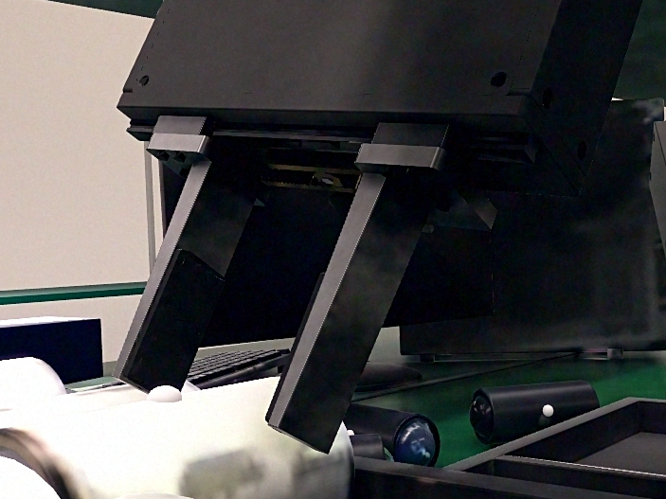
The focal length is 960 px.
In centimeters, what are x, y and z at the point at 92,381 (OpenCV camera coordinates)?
(-34.8, 19.1, 136.5)

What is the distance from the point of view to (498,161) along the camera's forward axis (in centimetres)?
25.4

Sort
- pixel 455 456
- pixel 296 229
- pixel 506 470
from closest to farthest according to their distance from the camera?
pixel 506 470 < pixel 455 456 < pixel 296 229

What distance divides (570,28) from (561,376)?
1.053 meters

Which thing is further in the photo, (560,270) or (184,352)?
(560,270)

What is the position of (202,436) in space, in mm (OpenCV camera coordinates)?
(-34, 49, 249)

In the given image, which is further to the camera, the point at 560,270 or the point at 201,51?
the point at 560,270

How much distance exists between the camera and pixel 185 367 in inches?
11.90

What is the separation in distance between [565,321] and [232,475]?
1.228 meters

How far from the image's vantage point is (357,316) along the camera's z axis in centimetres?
26.4

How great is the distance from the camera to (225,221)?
1.029 feet

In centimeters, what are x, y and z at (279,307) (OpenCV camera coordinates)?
(-6.8, 7.3, 120.5)

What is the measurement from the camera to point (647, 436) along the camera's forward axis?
0.800 metres

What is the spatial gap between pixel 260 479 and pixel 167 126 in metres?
0.124

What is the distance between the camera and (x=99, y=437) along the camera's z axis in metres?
0.229

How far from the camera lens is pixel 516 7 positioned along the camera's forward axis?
25.4 centimetres

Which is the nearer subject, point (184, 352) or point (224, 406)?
point (224, 406)

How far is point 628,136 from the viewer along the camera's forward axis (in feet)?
4.616

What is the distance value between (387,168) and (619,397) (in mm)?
890

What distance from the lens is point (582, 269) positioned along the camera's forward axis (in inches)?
55.76

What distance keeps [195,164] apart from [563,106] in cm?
11.9

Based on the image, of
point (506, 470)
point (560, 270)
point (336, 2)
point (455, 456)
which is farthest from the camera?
point (560, 270)

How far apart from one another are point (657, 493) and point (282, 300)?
27.53 inches
